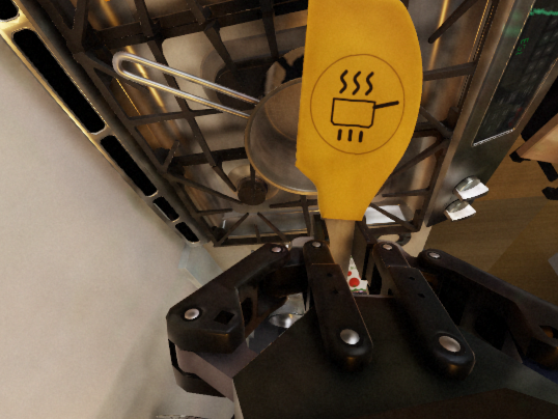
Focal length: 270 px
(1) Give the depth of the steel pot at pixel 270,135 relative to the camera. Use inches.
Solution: 16.4 in
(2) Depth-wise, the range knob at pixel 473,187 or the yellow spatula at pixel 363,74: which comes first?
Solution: the yellow spatula
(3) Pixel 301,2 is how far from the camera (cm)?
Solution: 32.3 cm
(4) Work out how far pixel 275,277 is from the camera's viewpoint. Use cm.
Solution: 11.9 cm
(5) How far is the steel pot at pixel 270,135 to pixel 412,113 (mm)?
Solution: 294 mm
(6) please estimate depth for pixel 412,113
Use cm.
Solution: 14.2 cm
